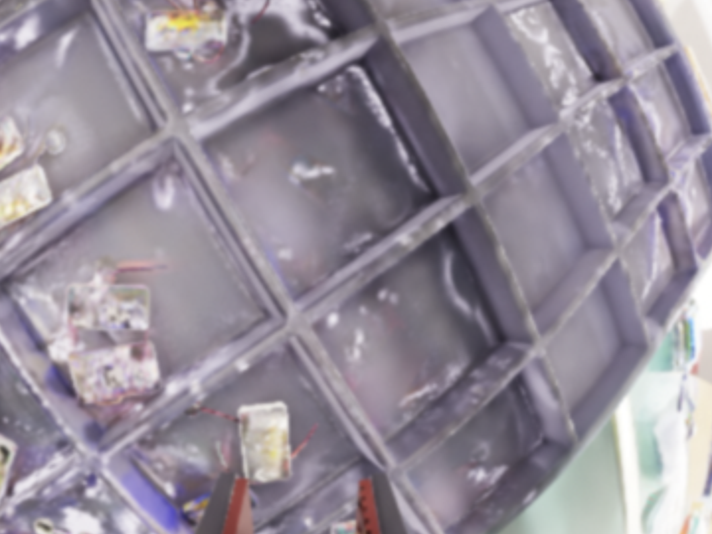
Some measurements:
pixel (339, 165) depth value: 153 millimetres
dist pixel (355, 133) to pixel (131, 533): 178 millimetres
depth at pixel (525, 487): 178 millimetres
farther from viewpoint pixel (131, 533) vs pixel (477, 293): Pixel (477, 293)
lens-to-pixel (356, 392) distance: 161 millimetres
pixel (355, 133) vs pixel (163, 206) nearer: Pixel (163, 206)
